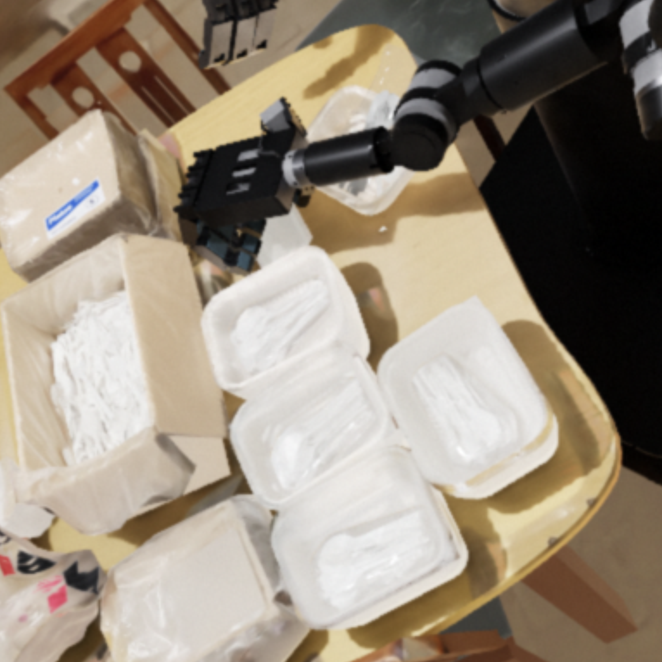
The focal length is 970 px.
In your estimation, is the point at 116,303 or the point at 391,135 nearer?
the point at 391,135

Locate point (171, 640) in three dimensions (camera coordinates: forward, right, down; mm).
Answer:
(1062, -181, 352)

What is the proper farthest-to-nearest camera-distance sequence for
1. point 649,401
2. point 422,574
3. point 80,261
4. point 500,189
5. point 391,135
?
point 500,189
point 649,401
point 80,261
point 391,135
point 422,574

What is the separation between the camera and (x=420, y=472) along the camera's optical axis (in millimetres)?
1012

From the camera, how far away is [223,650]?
101.3 cm

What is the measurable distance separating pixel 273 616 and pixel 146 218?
1.982 ft

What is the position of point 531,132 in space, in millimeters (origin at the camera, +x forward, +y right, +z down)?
(1722, 340, -334)

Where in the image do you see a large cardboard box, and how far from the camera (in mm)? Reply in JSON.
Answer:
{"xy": [118, 493], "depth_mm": 1110}

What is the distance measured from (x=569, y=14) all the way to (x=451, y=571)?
1.775 feet

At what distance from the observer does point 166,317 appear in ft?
3.992

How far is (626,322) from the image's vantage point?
1.492m

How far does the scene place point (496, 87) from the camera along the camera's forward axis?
0.978m

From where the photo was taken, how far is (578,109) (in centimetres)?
123.5

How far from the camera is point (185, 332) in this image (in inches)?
48.01

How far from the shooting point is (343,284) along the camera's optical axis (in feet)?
3.916

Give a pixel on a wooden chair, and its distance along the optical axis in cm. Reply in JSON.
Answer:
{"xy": [147, 80], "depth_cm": 165.0}

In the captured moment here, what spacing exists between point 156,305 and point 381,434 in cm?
35.5

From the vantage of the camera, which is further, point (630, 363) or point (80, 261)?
point (630, 363)

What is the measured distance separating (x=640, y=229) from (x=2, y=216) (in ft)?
3.042
